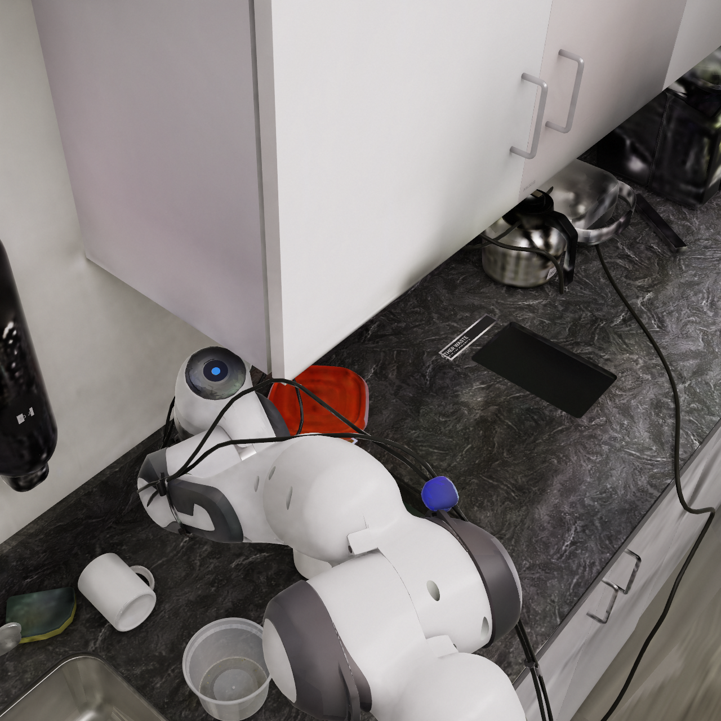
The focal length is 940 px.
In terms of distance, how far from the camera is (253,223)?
88.1 centimetres

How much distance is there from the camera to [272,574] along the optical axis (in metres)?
1.358

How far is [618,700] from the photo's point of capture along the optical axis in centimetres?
168.0

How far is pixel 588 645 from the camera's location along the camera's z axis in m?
1.758

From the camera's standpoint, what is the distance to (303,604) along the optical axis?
2.366ft

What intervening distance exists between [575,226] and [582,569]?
771 mm

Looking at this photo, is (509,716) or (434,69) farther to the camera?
(434,69)

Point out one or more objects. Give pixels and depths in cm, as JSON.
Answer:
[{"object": "white mug", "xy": [111, 581], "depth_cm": 126.4}, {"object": "container", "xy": [237, 675], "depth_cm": 123.9}, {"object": "sponge", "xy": [58, 607], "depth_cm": 128.8}, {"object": "cabinet door", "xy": [401, 102], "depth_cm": 92.0}]

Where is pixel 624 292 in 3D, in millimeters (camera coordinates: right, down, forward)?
(520, -135, 1852)

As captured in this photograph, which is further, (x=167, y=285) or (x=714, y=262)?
(x=714, y=262)

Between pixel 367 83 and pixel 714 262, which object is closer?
pixel 367 83

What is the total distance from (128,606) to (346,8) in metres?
0.833

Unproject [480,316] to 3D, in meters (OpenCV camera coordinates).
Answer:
(0.228, -0.083, 1.786)

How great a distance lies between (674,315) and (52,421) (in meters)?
1.213

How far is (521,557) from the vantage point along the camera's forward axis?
1391mm

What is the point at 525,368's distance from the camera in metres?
2.014

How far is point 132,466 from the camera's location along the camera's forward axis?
138.7 centimetres

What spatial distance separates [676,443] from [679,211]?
716 mm
